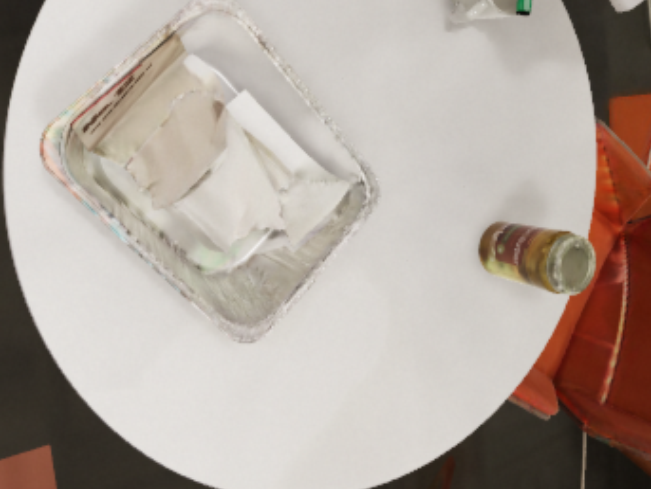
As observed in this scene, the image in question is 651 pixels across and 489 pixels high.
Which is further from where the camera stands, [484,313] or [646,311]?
[646,311]

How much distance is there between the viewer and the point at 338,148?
2.523 feet

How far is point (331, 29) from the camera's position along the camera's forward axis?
837 millimetres

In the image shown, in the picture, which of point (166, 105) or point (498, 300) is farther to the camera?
point (498, 300)

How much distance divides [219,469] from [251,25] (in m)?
0.55

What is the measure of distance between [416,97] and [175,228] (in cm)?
38.6

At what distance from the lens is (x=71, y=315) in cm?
75.1

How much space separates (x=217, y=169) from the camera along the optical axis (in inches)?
30.10

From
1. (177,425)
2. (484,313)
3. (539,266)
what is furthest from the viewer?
(484,313)

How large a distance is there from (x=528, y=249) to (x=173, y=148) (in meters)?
0.50

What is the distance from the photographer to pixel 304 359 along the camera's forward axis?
896mm

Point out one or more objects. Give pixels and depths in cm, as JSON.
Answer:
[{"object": "white paper", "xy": [251, 196], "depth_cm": 78.4}, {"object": "brown jar", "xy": [503, 239], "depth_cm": 95.5}]

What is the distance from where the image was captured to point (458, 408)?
1.03m

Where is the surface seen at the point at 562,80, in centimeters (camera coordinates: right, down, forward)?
(39.4, -27.3, 103.9)

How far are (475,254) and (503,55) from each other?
0.31 meters

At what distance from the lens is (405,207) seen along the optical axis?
36.75 inches

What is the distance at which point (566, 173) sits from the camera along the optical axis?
3.517ft

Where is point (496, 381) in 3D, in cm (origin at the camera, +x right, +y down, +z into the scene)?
(27.5, 21.9, 106.3)
